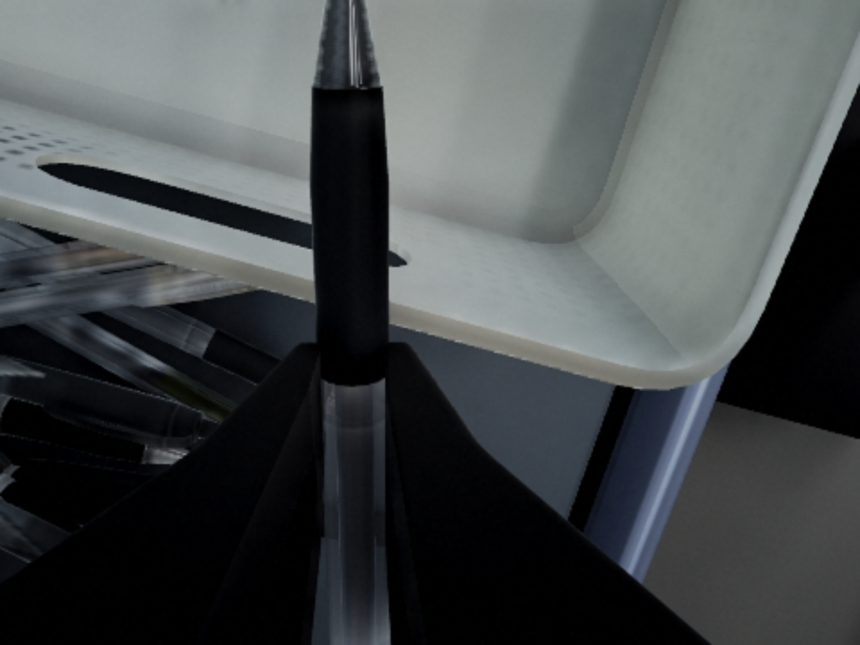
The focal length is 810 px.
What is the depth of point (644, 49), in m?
0.195
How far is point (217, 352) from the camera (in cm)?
21.5
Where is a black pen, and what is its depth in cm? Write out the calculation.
Pixel: (158, 425)
Endpoints: (53, 417), (66, 371)
Size in the image = √((66 - 53)² + (417 - 371)²) = 48 px
Real size ≈ 1.2 cm
Distance from the camera = focal length × real size / size in the image = 810 × 1.2 / 48 = 20.2 cm
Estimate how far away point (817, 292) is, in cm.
104.9
